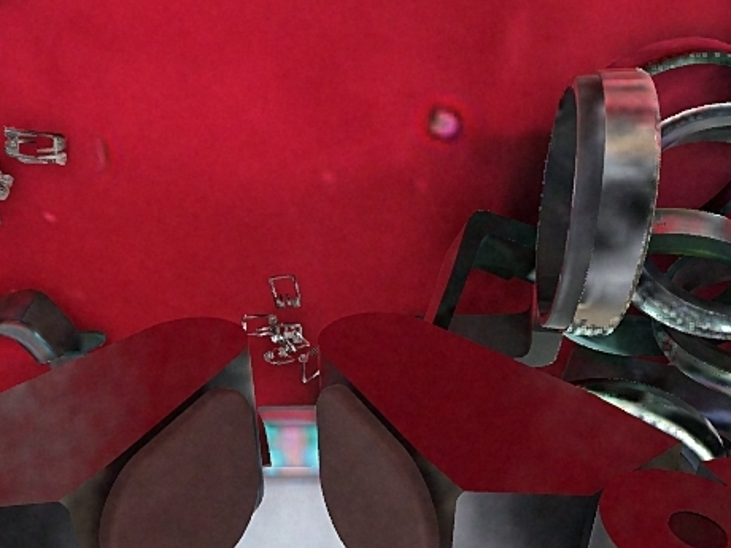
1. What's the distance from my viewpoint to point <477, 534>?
6.3 cm.
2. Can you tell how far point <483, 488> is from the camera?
6.1 cm.
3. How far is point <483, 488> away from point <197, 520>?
4.3 cm.
